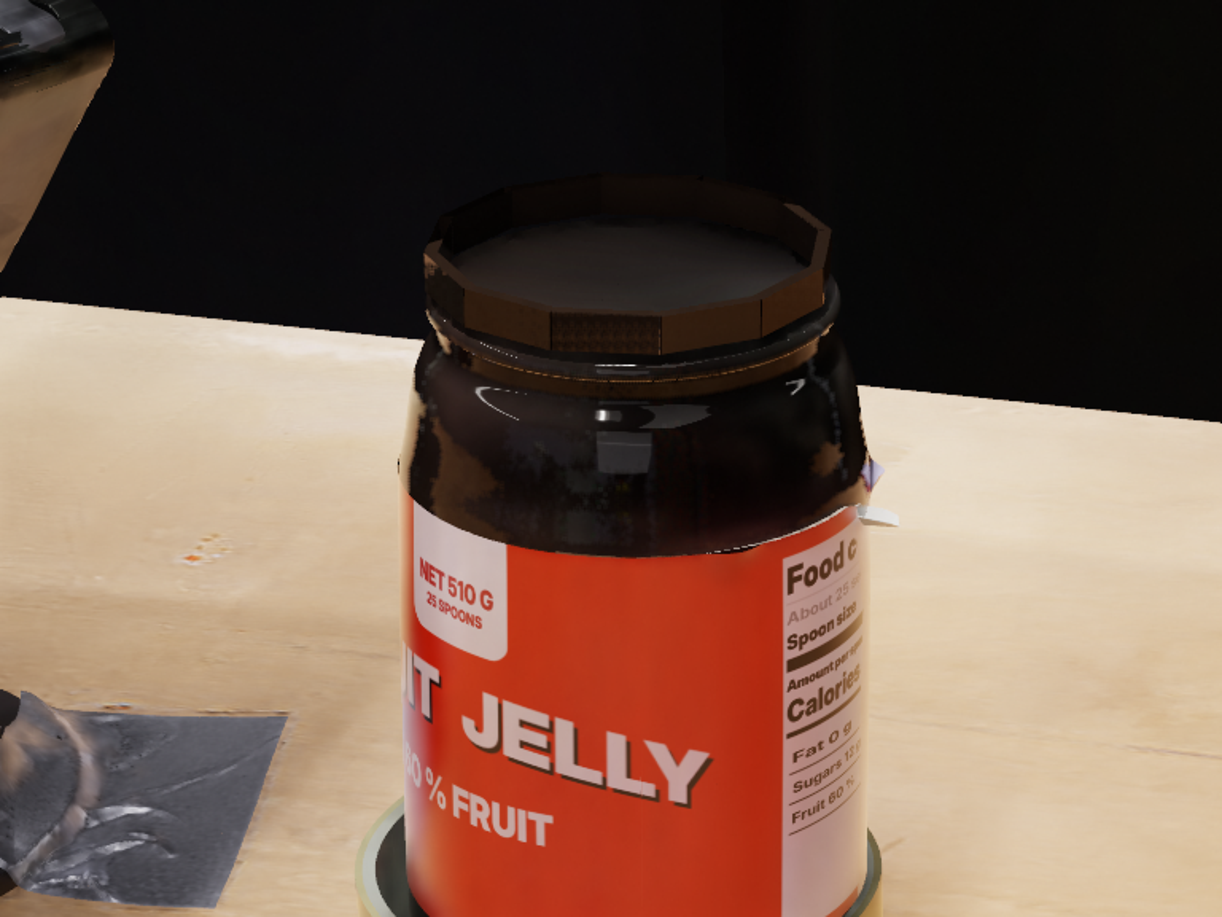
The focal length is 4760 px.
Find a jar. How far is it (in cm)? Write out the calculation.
Location: (654, 723)
Endpoints: (399, 544), (870, 544)
Size in pixels = 870 - 399 = 471 px
Actual size ≈ 7.0 cm
Distance from the camera = focal length · actual size / size in pixels = 4760 · 7.0 / 471 = 70.7 cm
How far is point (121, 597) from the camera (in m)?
0.90
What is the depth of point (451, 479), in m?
0.69
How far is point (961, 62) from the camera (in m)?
1.26
